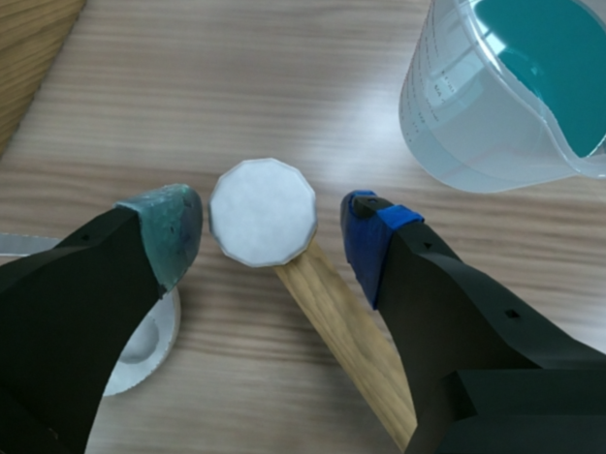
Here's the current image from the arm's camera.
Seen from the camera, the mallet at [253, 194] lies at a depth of 10.8 cm.
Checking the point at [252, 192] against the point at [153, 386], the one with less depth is the point at [252, 192].
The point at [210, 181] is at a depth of 17.1 cm.
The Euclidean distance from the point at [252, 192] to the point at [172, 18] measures 12.4 cm.
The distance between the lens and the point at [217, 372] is 16.3 cm.
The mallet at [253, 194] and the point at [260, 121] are 7.6 cm apart.
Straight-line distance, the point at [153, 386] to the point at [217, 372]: 2.9 cm.
